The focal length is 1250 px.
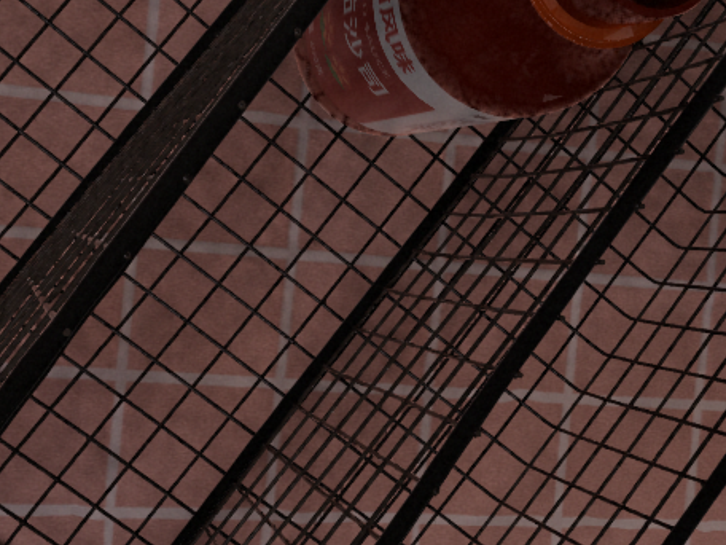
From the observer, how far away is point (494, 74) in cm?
23.7

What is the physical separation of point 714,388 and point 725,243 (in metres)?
0.05

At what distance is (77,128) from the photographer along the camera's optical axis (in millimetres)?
350

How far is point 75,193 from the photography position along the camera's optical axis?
0.30 metres

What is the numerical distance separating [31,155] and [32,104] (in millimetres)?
14

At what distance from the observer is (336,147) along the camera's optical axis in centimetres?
37.2

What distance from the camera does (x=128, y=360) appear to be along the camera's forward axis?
0.36 m

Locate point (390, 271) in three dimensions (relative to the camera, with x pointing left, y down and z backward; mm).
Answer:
(-7, 0, -331)

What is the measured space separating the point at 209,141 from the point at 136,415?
0.21 metres

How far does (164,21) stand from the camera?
0.36 m

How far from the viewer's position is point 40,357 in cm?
15.9

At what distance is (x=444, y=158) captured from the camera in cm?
38.4

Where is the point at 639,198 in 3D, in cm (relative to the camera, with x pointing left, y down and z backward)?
(-5.1, -1.4, -23.2)

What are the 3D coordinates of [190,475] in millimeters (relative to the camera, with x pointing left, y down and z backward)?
(51, 59, -367)

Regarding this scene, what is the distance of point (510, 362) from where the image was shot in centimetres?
22.6
